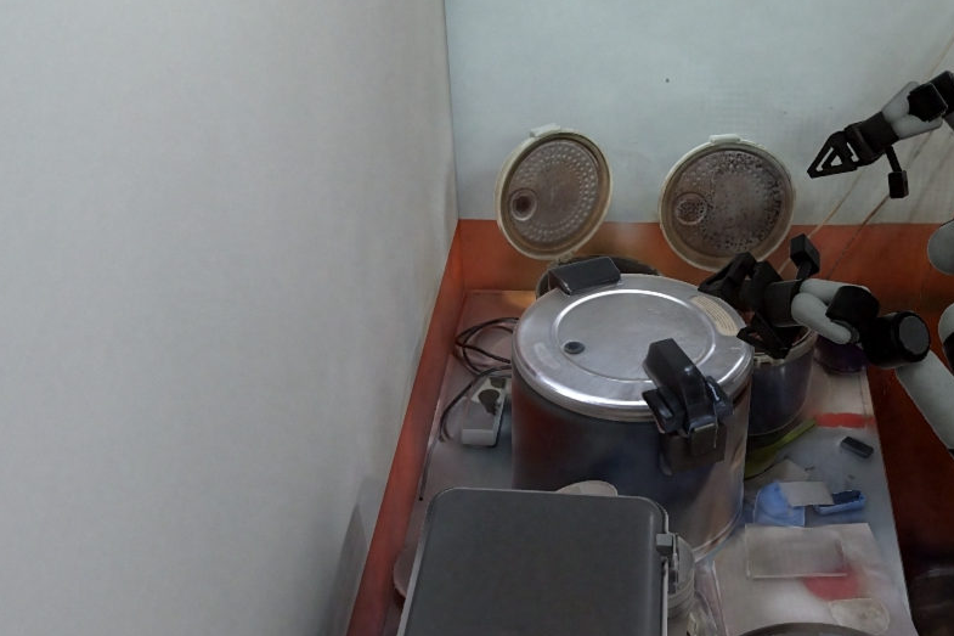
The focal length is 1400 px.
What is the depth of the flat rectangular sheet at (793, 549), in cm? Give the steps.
Actual size ≈ 14.8 cm
Endpoints: (747, 550), (842, 548)
Size in pixels = √((842 − 747)² + (550 − 548)²) = 95 px
Depth = focal length × actual size / size in pixels = 1400 × 14.8 / 95 = 218.1 cm
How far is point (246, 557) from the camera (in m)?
1.440
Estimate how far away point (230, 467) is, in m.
1.382
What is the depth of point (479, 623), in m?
1.677
